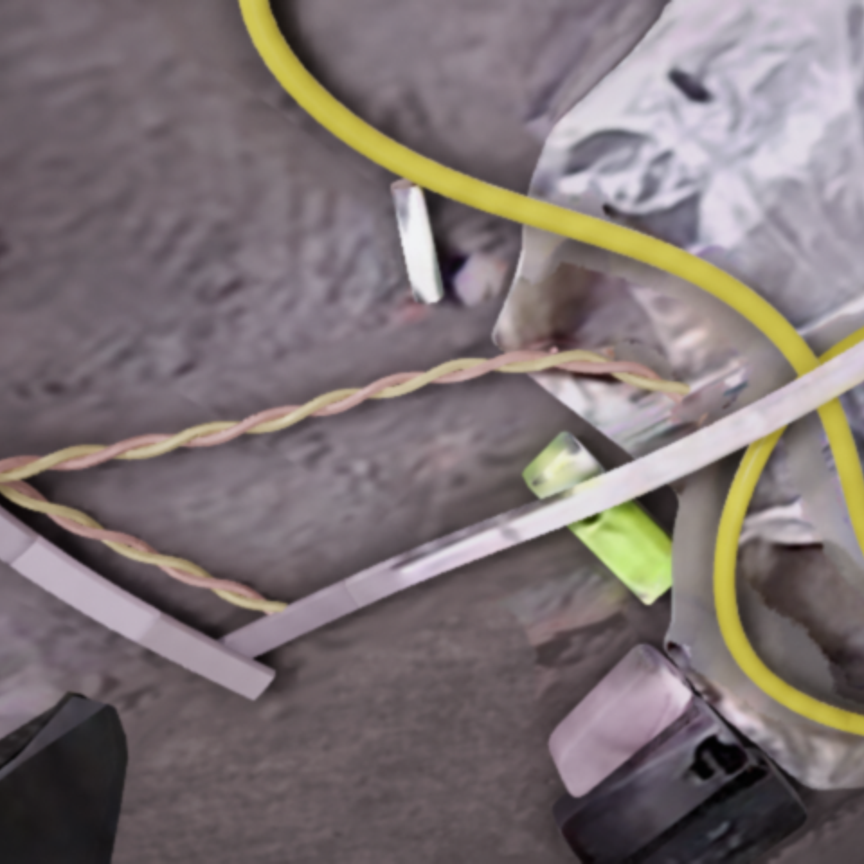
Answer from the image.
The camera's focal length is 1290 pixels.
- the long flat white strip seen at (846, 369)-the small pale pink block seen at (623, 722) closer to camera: the long flat white strip
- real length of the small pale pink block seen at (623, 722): 0.057 m
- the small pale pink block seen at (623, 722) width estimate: 0.027 m
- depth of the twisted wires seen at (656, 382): 0.389 m
